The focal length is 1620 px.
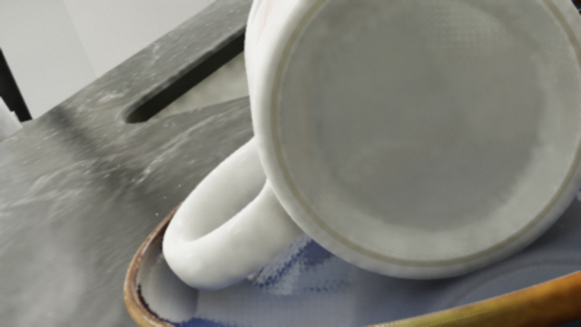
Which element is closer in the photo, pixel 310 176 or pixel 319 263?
pixel 310 176

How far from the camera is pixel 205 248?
396 millimetres

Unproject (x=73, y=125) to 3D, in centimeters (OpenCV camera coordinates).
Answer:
(-10.8, -1.9, 80.5)

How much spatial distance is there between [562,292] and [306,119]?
9.0cm

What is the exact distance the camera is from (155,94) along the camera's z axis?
813mm

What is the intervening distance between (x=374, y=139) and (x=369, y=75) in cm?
1.5

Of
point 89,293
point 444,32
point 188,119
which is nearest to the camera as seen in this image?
point 444,32

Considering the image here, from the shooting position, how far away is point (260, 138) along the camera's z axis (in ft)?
1.222

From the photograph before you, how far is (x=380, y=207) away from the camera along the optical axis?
381 mm

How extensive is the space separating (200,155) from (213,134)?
0.090 feet

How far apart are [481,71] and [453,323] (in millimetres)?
82

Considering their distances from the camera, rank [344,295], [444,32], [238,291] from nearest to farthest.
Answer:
1. [444,32]
2. [344,295]
3. [238,291]

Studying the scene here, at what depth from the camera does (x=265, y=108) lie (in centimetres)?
37.1

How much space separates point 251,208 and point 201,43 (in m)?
0.505

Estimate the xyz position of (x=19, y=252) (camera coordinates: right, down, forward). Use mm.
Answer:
(-101, 33, 603)

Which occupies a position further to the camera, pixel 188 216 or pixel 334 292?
pixel 188 216

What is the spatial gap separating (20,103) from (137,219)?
94.3 centimetres

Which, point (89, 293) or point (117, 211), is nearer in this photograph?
point (89, 293)

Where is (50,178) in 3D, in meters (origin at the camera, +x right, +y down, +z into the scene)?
(-0.105, 0.007, 0.707)

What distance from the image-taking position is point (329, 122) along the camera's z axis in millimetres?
375

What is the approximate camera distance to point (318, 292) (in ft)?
1.360

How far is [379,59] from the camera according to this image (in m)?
0.373

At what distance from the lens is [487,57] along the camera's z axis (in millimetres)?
374
